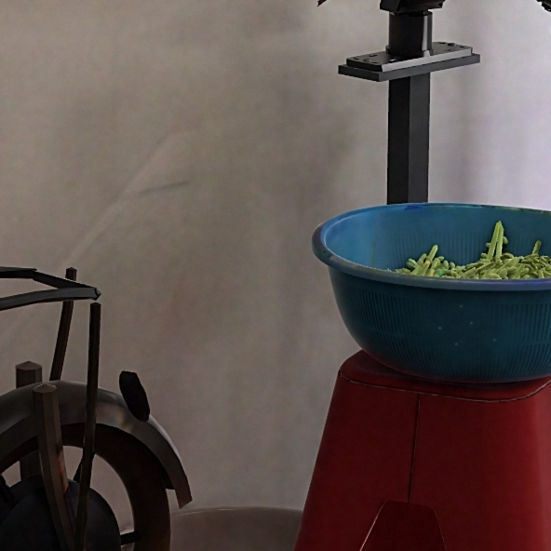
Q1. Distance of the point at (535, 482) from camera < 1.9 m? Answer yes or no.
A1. No.

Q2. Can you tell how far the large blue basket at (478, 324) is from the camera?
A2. Approx. 3.91 m.

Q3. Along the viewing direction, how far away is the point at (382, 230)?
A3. Approx. 4.23 m.

